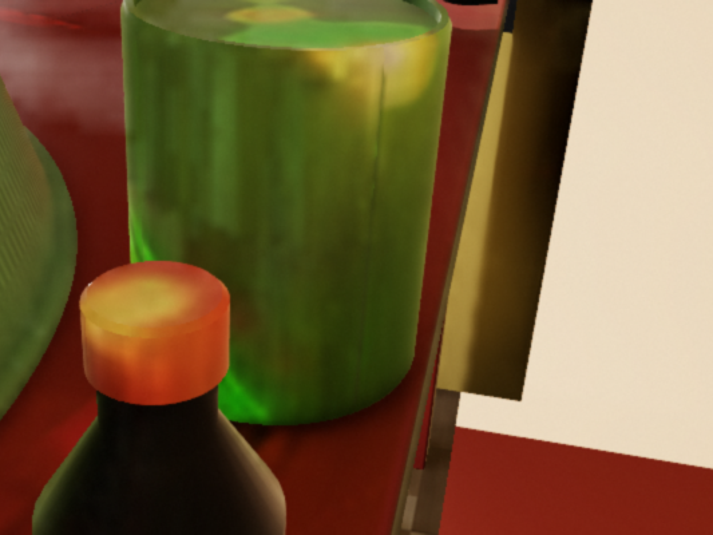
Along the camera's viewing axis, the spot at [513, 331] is 1.63 metres out.
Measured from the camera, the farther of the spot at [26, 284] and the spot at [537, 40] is the spot at [537, 40].
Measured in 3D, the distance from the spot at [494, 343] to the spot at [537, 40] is 0.49 metres.
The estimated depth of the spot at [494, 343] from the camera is 1.64 metres.
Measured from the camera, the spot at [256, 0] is 0.27 metres away.
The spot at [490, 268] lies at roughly 1.58 metres from the camera.
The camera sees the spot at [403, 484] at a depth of 0.26 metres.
